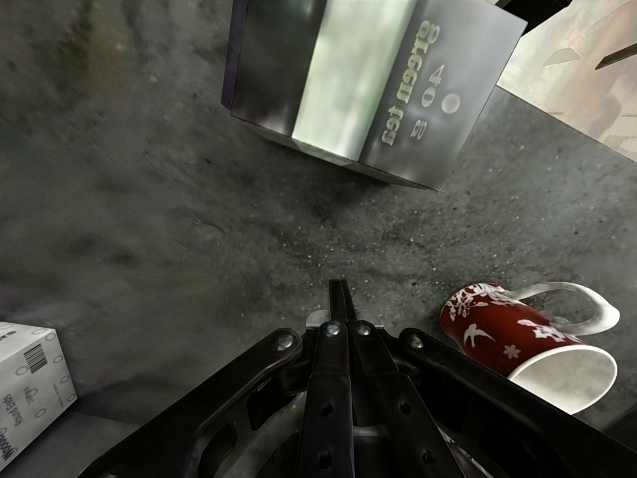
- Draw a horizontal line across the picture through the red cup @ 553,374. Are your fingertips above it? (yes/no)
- yes
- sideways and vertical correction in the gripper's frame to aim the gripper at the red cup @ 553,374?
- right by 22.9 cm, then down by 12.4 cm
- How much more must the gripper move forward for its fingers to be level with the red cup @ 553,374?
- about 3.5 cm
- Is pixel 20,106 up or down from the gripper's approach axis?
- up
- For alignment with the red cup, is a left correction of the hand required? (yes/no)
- no
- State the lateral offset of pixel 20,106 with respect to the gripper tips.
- left by 28.3 cm
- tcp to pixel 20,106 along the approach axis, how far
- about 10.0 cm
